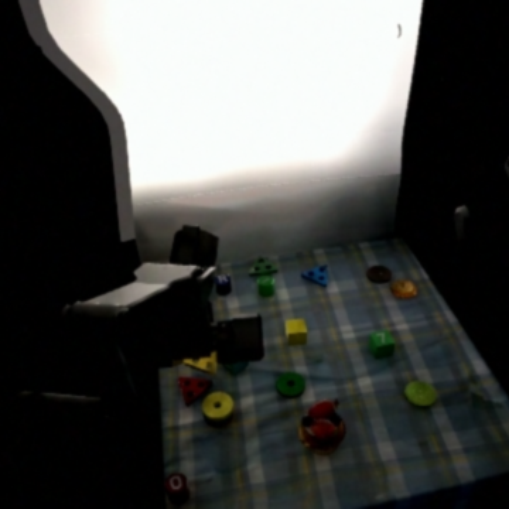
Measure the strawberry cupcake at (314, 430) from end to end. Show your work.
True span ≈ 6.7 cm
Opposite edges: (298, 436), (344, 421)
Span in pixels = √((344 − 298)² + (436 − 421)²) = 48 px
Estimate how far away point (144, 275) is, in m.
0.581
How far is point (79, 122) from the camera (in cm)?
104.7
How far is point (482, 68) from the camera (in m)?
1.103
